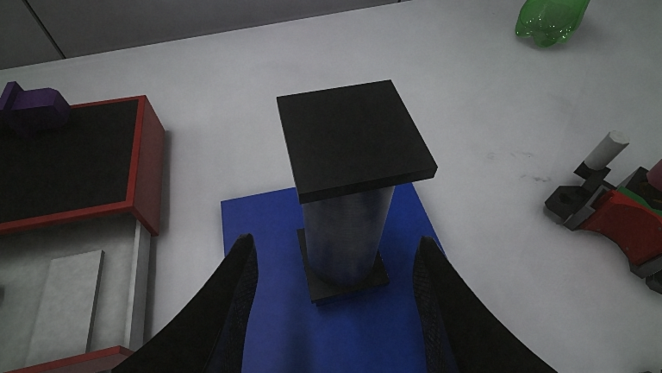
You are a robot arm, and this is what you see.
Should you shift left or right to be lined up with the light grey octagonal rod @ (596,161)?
right
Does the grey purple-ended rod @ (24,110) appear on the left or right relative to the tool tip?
left
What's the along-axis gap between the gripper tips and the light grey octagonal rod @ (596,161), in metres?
approximately 0.110 m
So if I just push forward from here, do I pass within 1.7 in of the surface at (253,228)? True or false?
false
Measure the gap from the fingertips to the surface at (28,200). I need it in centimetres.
approximately 20.8 cm
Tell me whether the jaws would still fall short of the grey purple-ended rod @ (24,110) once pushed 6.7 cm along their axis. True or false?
true
